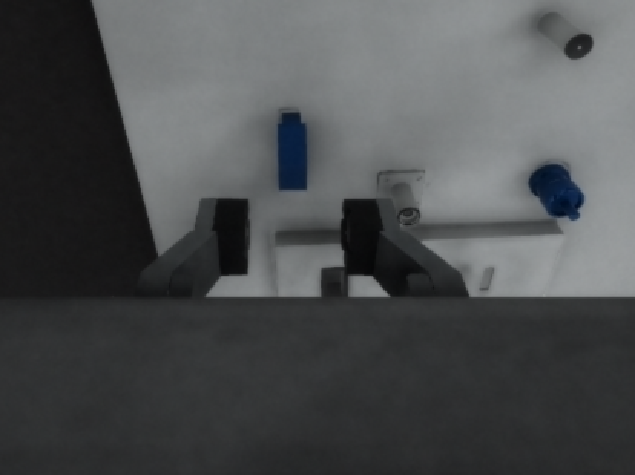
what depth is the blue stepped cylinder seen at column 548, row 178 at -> About 19.0 centimeters
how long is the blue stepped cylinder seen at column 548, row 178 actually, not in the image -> About 2.3 centimeters
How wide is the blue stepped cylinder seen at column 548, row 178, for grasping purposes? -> About 1.3 centimeters
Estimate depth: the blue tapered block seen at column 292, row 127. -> About 16.9 centimeters
